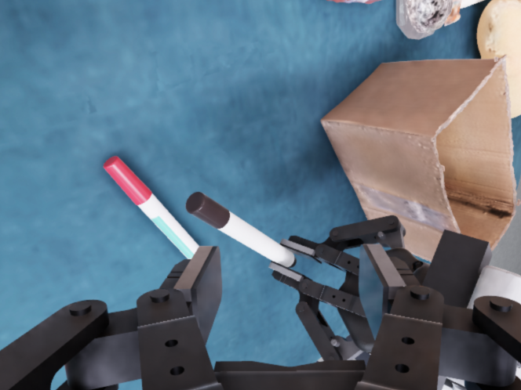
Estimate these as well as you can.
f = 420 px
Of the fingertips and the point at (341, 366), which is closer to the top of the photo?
the fingertips
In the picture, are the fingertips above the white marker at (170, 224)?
no
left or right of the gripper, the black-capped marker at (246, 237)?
left
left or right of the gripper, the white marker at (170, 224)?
left
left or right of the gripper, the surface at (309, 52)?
right
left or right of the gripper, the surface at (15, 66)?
left
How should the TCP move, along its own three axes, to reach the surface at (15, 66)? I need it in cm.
19.1 to the left; 8.0 up; 16.5 forward
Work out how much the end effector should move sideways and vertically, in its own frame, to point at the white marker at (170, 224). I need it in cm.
10.9 to the left; 5.4 down
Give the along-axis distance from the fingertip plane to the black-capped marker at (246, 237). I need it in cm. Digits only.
16.6
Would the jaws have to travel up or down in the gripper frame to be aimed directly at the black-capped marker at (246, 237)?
down
